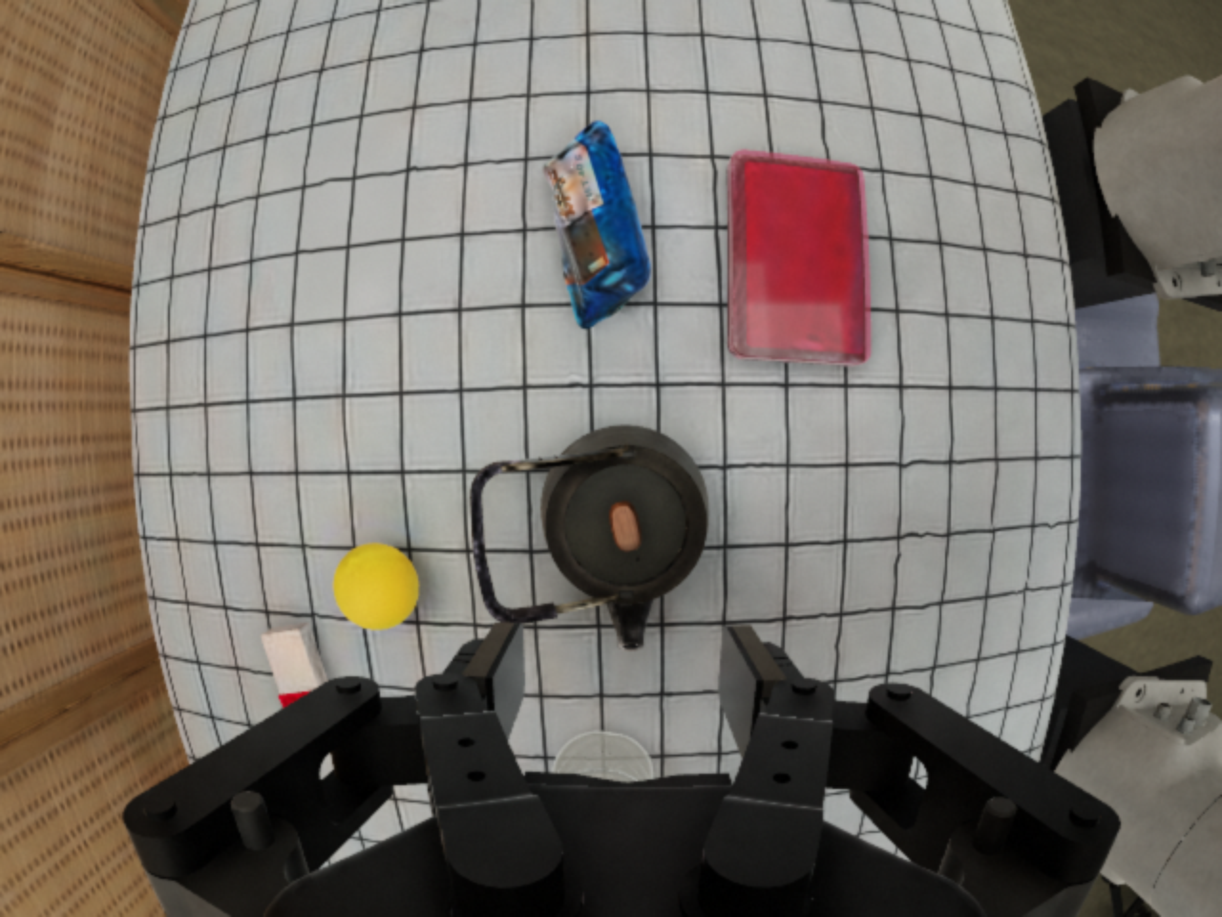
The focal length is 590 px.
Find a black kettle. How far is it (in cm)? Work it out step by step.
Pixel: (629, 440)
Opposite edges: (470, 500), (700, 554)
Span in pixels = √((700 − 470)² + (554 − 500)²) = 236 px
Physical span ≈ 11.4 cm
Depth = focal length × physical span ÷ span in pixels = 590 × 11.4 ÷ 236 = 28.5 cm
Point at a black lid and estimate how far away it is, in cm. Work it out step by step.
Pixel: (615, 516)
Opposite edges: (572, 497), (679, 551)
Span in pixels = √((679 − 572)² + (551 − 497)²) = 120 px
Physical span ≈ 5.9 cm
Depth = focal length × physical span ÷ span in pixels = 590 × 5.9 ÷ 120 = 29.0 cm
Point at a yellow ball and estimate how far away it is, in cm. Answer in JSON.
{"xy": [390, 587], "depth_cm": 30.1}
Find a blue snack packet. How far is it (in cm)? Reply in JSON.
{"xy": [587, 165], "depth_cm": 29.0}
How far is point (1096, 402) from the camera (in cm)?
45.8
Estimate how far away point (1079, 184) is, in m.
0.33
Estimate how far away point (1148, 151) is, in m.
0.25
